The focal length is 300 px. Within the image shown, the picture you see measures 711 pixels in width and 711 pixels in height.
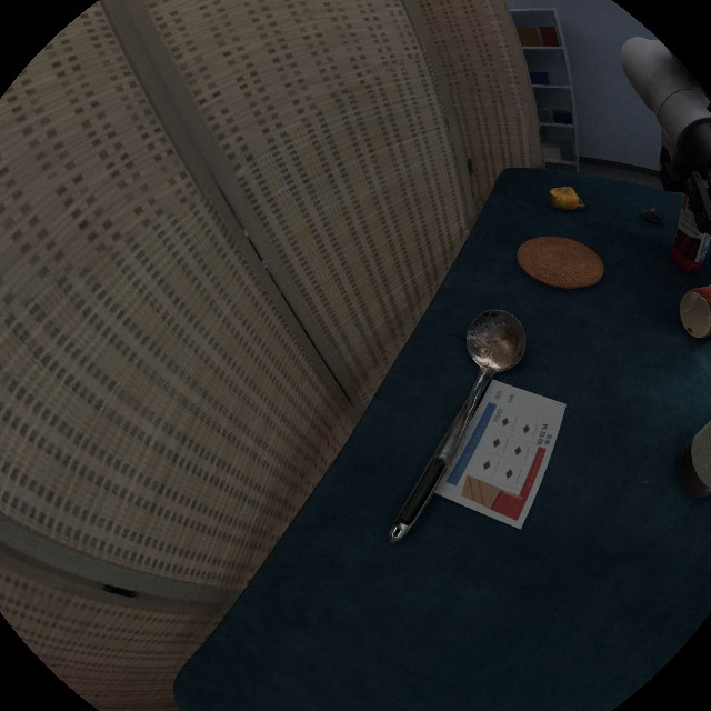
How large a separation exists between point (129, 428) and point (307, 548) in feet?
0.721

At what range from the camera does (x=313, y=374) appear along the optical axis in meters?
0.595

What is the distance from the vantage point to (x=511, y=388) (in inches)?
12.06

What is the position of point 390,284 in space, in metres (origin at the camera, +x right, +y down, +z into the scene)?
(0.074, -0.148, 0.621)

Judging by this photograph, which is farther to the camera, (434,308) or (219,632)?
(434,308)

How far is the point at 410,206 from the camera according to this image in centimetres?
54.4

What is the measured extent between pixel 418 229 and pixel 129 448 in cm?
61.4

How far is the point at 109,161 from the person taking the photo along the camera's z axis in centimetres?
20.2

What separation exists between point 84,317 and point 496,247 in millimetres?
606

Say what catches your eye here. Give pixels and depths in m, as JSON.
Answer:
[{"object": "white printed card", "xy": [494, 489], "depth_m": 0.245}, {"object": "round woven coaster", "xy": [539, 263], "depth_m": 0.410}, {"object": "silver ladle", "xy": [492, 326], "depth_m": 0.333}]

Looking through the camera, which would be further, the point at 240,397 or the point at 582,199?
the point at 582,199

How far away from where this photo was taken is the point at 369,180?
1.554 ft

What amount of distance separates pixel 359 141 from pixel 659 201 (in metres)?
0.786

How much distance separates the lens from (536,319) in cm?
35.5

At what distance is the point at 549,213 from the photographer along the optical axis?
1.662 ft

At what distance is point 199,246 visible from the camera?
339mm

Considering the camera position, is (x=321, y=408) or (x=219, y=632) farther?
(x=321, y=408)

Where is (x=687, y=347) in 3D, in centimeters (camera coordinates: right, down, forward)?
(44.5, -1.1, 22.8)
